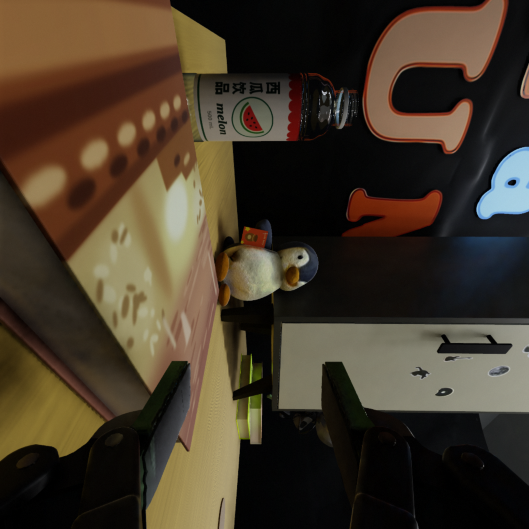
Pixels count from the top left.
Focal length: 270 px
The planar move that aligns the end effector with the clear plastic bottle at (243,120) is 1.8 centimeters to the left and 16.9 centimeters up.
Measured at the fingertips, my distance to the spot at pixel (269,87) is 27.1 centimeters.
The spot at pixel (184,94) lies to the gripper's left.
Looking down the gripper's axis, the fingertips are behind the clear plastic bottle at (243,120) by 19.1 centimeters.
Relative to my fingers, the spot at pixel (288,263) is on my right.
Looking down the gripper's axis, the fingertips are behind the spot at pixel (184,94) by 10.0 centimeters.
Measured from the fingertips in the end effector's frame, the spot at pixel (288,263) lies 5.2 centimeters to the right, 2.7 centimeters down and 43.0 centimeters forward.
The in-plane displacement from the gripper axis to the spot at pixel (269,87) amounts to 0.9 centimeters to the right and 19.8 centimeters up.
